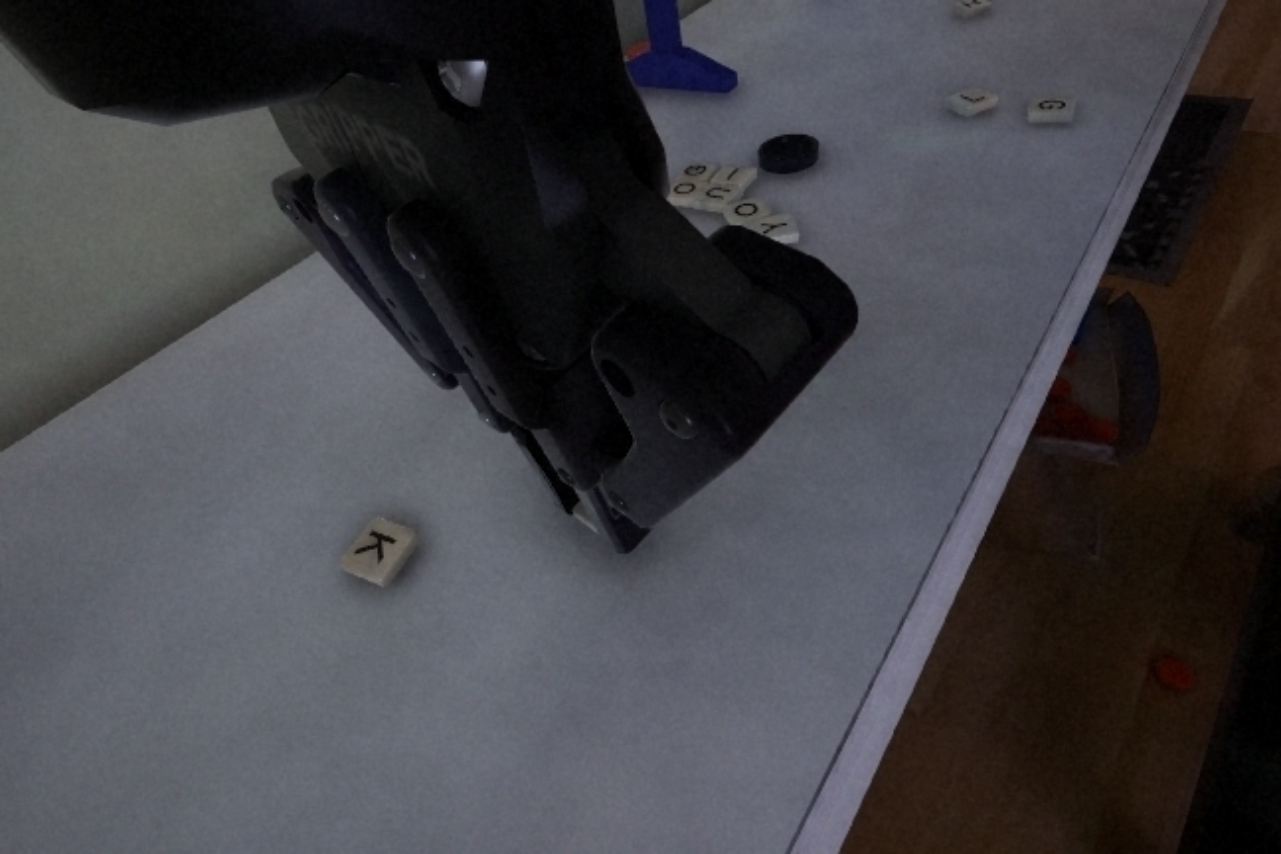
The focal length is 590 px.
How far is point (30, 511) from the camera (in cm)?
23.8
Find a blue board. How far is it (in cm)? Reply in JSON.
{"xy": [663, 24], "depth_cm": 38.0}
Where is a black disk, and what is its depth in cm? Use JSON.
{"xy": [799, 157], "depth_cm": 29.9}
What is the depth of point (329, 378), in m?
0.260
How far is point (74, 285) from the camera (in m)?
0.327
